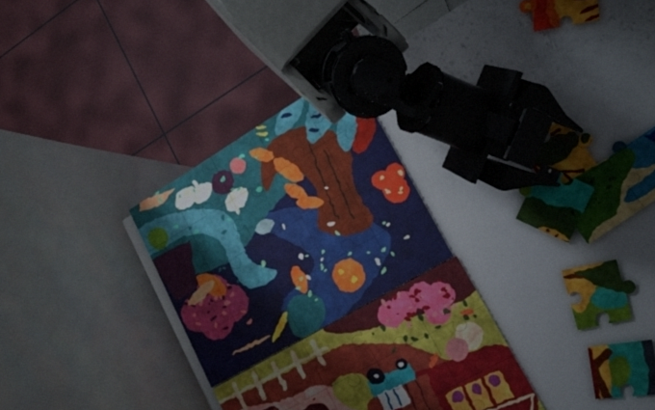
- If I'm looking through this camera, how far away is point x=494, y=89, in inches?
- 26.7 inches, roughly.
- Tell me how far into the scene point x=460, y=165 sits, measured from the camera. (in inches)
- It's about 27.2 inches away.
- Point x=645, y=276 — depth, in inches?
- That's 28.4 inches.
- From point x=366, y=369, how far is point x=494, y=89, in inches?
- Roughly 12.5 inches in a straight line.
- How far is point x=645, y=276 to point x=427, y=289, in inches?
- Roughly 8.2 inches.
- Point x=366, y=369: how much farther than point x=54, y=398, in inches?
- Around 5.5 inches deeper.
